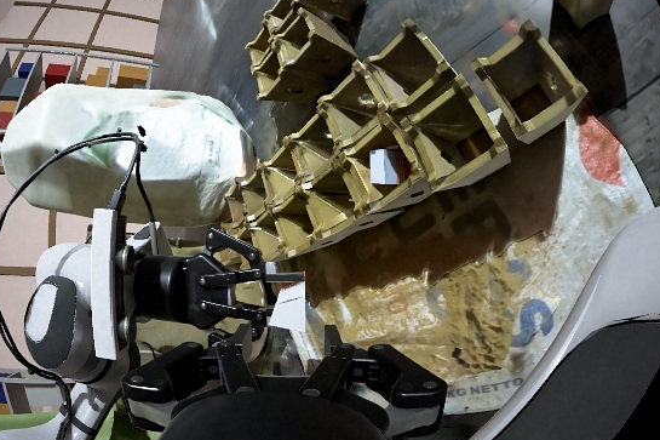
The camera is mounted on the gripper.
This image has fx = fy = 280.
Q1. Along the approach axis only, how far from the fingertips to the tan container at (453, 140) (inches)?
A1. 5.3 inches

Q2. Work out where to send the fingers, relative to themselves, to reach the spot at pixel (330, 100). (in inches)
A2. 2.1 inches to the right, 10.6 inches up, 7.1 inches forward

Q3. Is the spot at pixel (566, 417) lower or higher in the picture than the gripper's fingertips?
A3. Lower

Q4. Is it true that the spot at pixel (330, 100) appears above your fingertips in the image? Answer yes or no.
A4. Yes

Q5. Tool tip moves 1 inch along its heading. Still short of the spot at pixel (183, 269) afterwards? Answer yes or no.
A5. Yes

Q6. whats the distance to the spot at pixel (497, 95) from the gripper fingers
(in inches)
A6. 11.4 inches

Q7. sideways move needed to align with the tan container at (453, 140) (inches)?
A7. 8.9 inches to the right

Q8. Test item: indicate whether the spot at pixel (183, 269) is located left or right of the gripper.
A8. Left

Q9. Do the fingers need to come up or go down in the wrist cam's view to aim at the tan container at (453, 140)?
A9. Up

